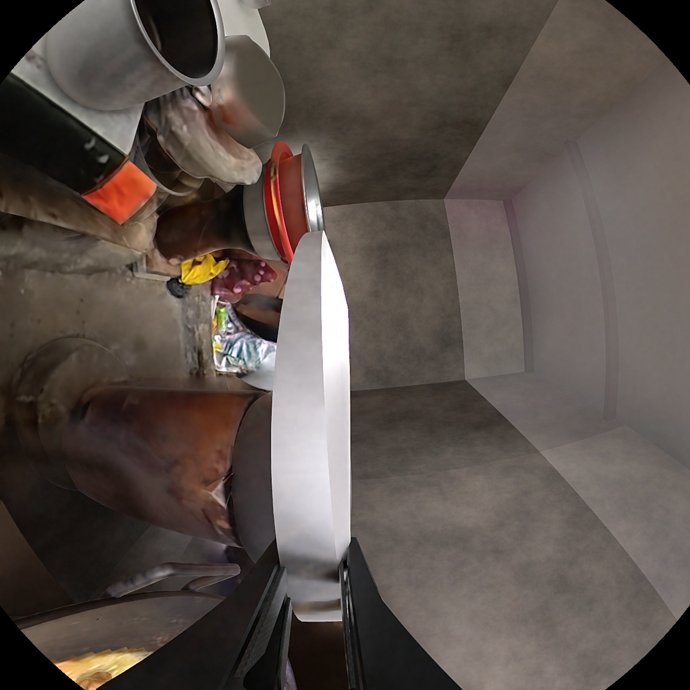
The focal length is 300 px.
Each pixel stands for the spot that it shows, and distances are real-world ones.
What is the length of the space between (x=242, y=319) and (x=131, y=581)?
1763 millimetres

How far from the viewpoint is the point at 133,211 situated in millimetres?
432

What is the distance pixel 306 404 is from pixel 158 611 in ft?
0.84

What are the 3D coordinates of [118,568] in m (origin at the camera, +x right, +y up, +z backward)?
(-0.871, -0.858, -0.672)

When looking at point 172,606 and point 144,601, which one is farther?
point 172,606

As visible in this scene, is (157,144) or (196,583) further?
(157,144)

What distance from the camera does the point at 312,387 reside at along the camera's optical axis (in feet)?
0.24

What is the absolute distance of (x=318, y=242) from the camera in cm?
11.0

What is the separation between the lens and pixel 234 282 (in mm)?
1634

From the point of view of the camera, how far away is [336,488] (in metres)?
0.07

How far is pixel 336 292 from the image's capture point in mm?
111

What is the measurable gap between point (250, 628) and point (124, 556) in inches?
53.47

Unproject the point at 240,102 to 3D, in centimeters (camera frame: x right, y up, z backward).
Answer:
(-18.7, 43.5, -38.6)

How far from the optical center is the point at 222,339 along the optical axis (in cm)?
180.1

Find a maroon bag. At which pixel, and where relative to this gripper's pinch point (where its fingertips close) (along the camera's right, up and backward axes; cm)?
(242, 279), offset (-59.1, 45.5, -155.5)

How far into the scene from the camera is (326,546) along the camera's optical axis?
0.218ft

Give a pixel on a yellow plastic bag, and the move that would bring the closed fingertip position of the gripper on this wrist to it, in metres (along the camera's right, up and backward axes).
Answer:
(207, 269), offset (-0.692, 0.459, -1.293)

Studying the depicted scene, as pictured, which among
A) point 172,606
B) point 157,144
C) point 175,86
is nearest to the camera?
point 172,606

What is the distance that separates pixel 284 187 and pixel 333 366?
0.98 meters
